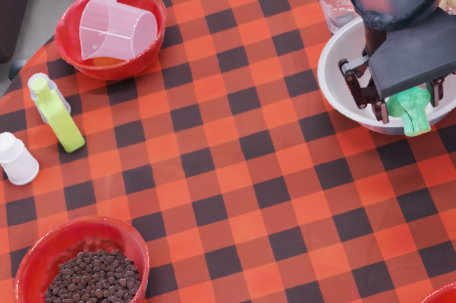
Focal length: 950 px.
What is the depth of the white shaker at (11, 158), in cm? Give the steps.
True size: about 3.9 cm
Edge pixels: (1, 166), (27, 149)
Apparent size = sqrt((27 - 1)^2 + (166 - 149)^2) = 31 px
Distance = focal length * true size / apparent size = 950 * 3.9 / 31 = 119.5 cm
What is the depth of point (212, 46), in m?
1.34
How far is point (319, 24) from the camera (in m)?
1.33
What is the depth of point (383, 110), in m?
1.03
